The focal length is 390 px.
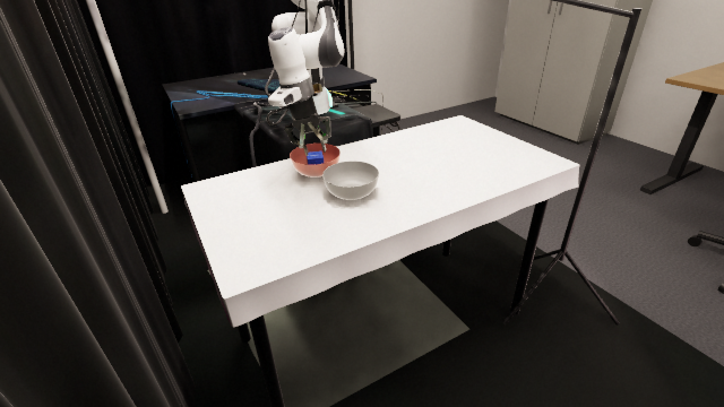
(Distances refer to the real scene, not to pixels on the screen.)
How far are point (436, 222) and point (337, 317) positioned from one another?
0.868m

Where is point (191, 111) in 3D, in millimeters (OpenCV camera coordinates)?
(-900, -487, 2087)

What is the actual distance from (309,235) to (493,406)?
37.35 inches

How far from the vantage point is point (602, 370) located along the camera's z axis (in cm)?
151.5

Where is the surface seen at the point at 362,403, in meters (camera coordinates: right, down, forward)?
(0.002, 0.725, 1.434)

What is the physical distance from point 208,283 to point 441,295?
1159 millimetres

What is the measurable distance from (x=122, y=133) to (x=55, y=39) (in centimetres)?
134.4

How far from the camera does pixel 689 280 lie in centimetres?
190.6

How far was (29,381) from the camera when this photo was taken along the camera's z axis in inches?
15.39

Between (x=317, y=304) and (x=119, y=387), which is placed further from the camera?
(x=317, y=304)

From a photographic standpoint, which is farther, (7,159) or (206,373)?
(206,373)

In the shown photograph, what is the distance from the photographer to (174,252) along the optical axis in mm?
2212

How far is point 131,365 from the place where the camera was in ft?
2.437

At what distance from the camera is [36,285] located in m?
0.407

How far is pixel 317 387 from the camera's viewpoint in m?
1.490

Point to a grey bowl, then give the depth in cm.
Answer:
(358, 179), 129.1 cm

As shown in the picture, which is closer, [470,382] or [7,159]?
[7,159]

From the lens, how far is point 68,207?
64.8cm
